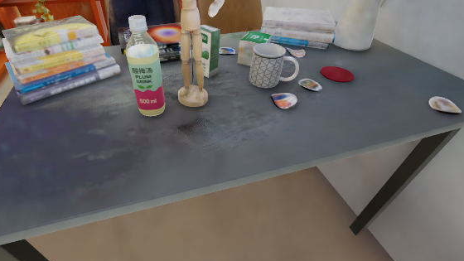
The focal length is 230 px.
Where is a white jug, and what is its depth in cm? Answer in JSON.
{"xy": [352, 23], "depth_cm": 74.5}
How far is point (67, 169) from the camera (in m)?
0.409
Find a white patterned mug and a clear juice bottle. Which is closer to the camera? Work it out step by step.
White patterned mug: pixel (263, 78), depth ≈ 58.6 cm
Clear juice bottle: pixel (148, 58), depth ≈ 42.8 cm
Comparison: 42.8 < 58.6
Closer: clear juice bottle
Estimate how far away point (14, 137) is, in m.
0.470
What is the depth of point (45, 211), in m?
0.350
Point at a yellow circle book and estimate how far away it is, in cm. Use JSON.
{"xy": [40, 36], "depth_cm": 58.8}
